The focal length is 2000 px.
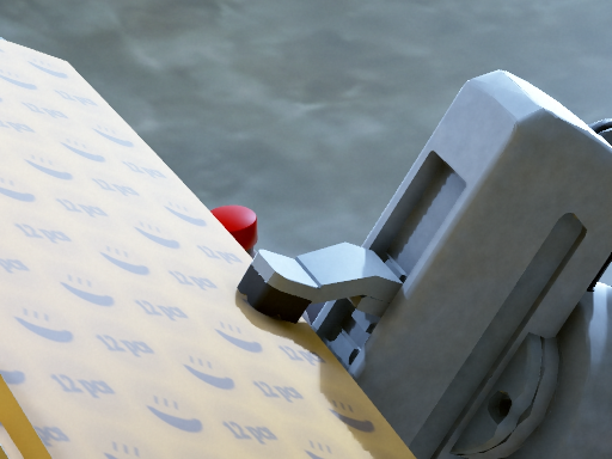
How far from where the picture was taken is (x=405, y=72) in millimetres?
2122

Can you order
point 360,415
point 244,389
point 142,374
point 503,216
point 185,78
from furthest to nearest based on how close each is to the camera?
point 185,78 → point 503,216 → point 360,415 → point 244,389 → point 142,374

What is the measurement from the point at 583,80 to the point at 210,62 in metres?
0.397

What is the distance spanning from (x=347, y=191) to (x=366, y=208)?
35 mm

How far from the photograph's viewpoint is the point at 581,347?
0.694 meters

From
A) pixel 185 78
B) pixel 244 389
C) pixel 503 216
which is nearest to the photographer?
pixel 244 389

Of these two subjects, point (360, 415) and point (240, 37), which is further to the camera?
point (240, 37)

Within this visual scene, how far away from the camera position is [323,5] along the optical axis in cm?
225.8

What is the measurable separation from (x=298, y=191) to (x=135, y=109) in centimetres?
23.5

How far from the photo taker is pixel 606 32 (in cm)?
219.9

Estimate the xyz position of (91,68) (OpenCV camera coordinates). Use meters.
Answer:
(-0.229, -0.172, 2.130)

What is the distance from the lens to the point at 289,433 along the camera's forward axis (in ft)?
1.855

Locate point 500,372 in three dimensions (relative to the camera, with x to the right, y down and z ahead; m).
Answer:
(0.068, 0.050, 0.695)

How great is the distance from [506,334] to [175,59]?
1490mm

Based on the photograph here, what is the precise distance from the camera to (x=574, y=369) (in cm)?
69.4

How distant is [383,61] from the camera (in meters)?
2.143

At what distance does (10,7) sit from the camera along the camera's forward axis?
2.255 meters

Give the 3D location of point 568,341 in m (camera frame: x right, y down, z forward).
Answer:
(0.092, 0.039, 0.699)

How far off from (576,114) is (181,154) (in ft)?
1.342

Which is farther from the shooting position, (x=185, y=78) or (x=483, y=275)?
(x=185, y=78)

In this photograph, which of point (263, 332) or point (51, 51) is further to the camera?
point (51, 51)

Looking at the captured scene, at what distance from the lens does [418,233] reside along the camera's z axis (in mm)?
669

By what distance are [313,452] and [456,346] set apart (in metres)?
0.125
